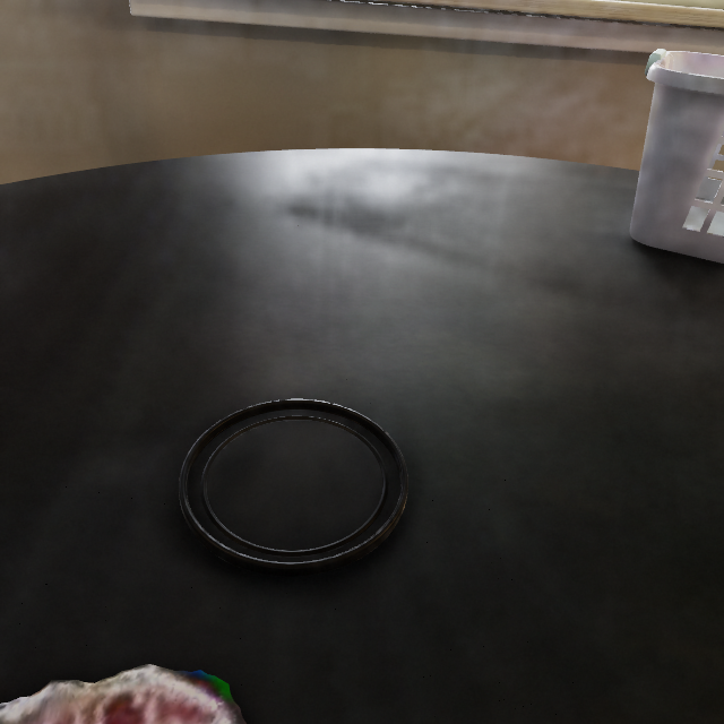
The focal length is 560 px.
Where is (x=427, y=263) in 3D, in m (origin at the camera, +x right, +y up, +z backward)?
(0.043, 0.065, -0.368)

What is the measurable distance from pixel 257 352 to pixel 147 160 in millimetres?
702

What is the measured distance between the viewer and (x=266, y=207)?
430 mm

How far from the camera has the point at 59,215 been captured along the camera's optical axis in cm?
38.9

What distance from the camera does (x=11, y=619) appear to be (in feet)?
0.513

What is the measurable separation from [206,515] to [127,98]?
79.2 centimetres

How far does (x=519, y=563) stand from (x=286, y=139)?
79.6cm

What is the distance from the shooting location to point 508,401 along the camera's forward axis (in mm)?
254

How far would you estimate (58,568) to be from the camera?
170 mm

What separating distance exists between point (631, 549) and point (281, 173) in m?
0.421

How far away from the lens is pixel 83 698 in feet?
0.450

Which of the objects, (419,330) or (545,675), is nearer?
(545,675)

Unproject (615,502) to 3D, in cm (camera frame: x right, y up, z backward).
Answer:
(9.4, -5.2, -20.8)

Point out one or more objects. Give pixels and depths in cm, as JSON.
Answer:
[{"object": "black round lid", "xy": [259, 467], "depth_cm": 20.7}]

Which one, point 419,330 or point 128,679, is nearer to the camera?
point 128,679

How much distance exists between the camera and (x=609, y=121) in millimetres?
887

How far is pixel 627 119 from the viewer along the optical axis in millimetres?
888

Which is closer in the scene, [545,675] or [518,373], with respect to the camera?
[545,675]
